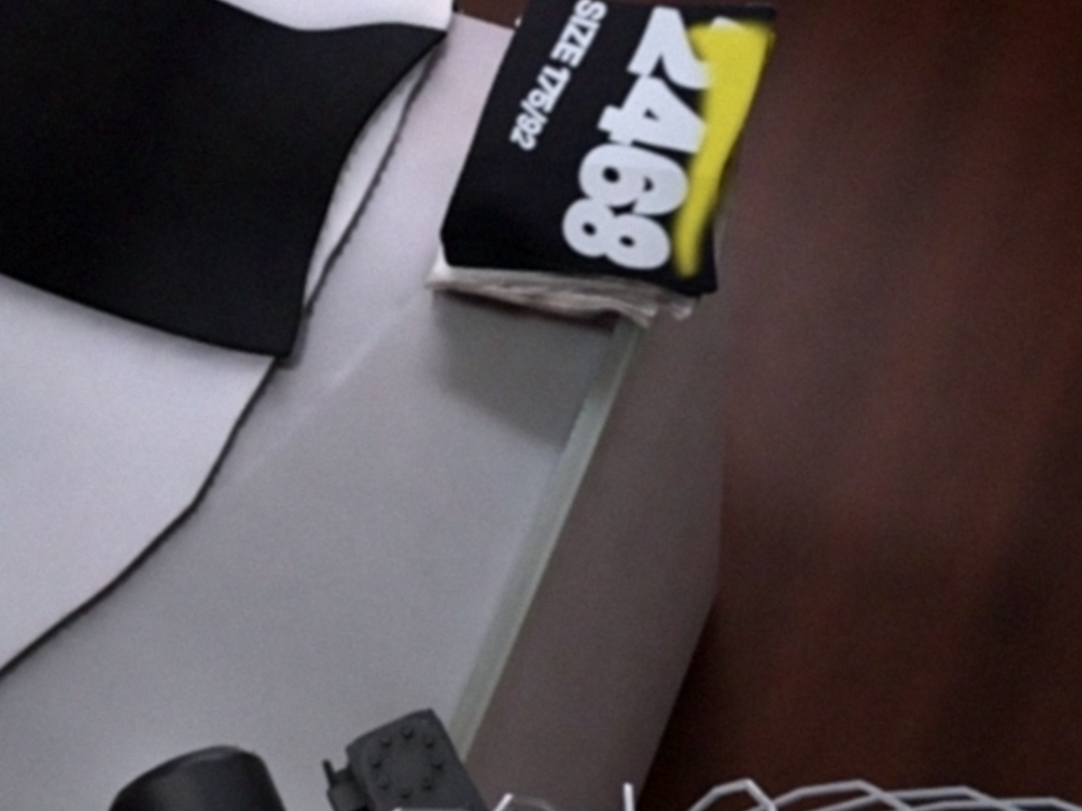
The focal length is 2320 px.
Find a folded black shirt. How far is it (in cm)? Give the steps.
Position in the image: (587, 136)
Opposite edges: (482, 108), (727, 160)
Apparent size = √((727 - 482)² + (160 - 108)²) = 250 px
Real size ≈ 13.4 cm
Depth = focal length · real size / apparent size = 2320 · 13.4 / 250 = 124.4 cm
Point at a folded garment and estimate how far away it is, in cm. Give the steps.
Position in the image: (566, 300)
Opposite edges: (487, 287), (657, 312)
Apparent size = √((657 - 487)² + (312 - 287)²) = 172 px
Real size ≈ 9.2 cm
Depth = focal length · real size / apparent size = 2320 · 9.2 / 172 = 124.1 cm
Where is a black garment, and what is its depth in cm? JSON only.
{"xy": [64, 65], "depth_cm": 129.6}
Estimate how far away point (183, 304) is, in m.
1.221
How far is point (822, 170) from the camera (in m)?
2.069
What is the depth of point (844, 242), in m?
2.035
